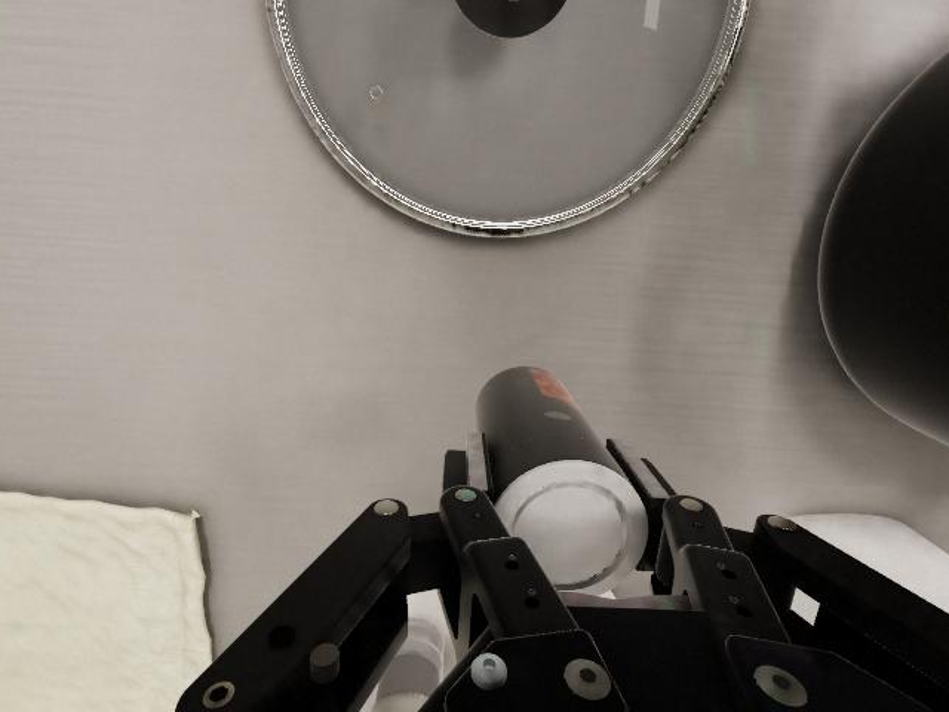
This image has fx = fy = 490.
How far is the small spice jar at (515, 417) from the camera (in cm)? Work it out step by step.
Actual span ≈ 3.8 cm
Endpoints: (476, 423), (579, 408)
Span in pixels = √((579 - 476)² + (423 - 408)²) = 104 px
Distance from the camera = focal length × actual span / span in pixels = 490 × 3.8 / 104 = 17.9 cm
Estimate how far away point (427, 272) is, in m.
0.293
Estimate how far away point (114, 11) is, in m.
0.256
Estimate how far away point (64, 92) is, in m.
0.267
